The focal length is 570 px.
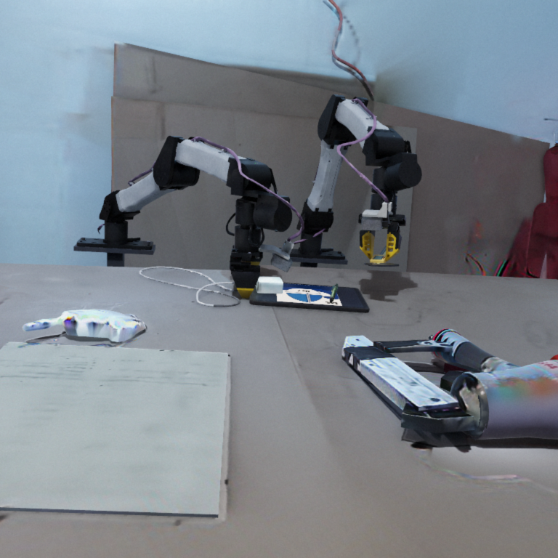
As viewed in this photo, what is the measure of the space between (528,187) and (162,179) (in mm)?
1892

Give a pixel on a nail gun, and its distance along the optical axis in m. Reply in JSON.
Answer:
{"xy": [482, 383], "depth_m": 0.692}

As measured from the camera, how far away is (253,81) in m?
2.16

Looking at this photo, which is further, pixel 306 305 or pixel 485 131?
pixel 485 131

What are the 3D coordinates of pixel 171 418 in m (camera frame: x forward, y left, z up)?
(0.699, 0.131, -0.171)

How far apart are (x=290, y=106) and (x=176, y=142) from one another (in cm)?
102.7

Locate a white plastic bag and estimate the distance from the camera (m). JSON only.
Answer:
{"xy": [129, 325], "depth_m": 0.939}

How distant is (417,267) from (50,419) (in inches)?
78.97

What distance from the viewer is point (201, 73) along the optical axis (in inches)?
82.67

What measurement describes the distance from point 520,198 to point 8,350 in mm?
2335

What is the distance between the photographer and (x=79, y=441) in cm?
63.5

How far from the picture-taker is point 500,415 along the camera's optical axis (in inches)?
26.67

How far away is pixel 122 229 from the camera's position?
155.8 cm

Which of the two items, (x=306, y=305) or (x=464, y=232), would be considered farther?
(x=464, y=232)

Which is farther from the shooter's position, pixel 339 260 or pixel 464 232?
pixel 464 232

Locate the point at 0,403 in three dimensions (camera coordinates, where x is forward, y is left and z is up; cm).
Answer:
(70.0, 34.1, -15.3)

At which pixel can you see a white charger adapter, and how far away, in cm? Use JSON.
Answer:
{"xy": [275, 286], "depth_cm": 123.1}

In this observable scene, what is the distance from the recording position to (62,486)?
55.7cm

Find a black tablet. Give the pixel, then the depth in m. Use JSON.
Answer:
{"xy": [356, 304], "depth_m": 1.205}

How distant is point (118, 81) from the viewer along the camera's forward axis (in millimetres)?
2018

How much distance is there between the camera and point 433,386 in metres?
0.76

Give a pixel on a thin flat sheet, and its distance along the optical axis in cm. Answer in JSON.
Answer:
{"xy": [115, 458], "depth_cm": 60.8}
